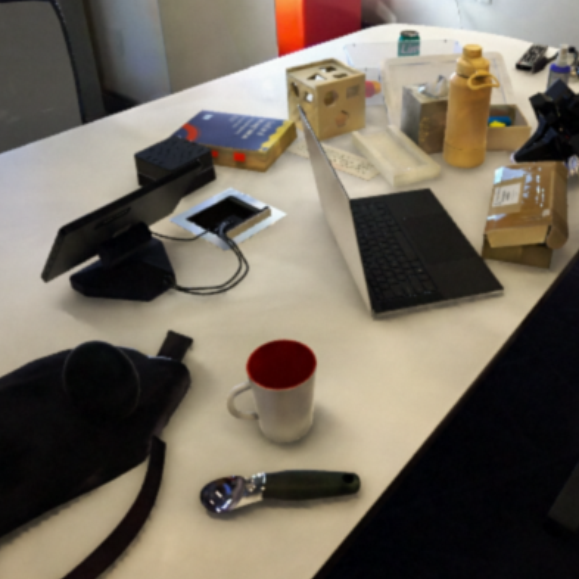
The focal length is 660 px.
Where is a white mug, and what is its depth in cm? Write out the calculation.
Pixel: (295, 377)
Edge pixels: (260, 425), (306, 345)
Size in pixels = sqrt((306 - 260)**2 + (425 - 345)**2) = 92 px
Physical size ~ 11.7 cm
Depth = focal length * physical size / size in pixels = 660 * 11.7 / 92 = 83.9 cm
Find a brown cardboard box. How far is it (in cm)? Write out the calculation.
Pixel: (537, 206)
Edge pixels: (489, 204), (566, 217)
Size in pixels = sqrt((566 - 489)**2 + (217 - 204)**2) = 78 px
Physical size ~ 14.5 cm
Depth = focal length * physical size / size in pixels = 660 * 14.5 / 78 = 122.7 cm
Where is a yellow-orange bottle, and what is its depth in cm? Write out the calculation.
Pixel: (472, 127)
Edge pixels: (446, 118), (487, 122)
Size in pixels = sqrt((487 - 446)**2 + (122 - 118)**2) = 41 px
Physical size ~ 8.7 cm
Depth = focal length * physical size / size in pixels = 660 * 8.7 / 41 = 140.0 cm
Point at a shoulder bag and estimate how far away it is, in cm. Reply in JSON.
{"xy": [12, 473], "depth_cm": 76.5}
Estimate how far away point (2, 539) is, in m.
0.740
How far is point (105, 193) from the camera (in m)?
1.364
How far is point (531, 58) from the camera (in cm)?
202.4
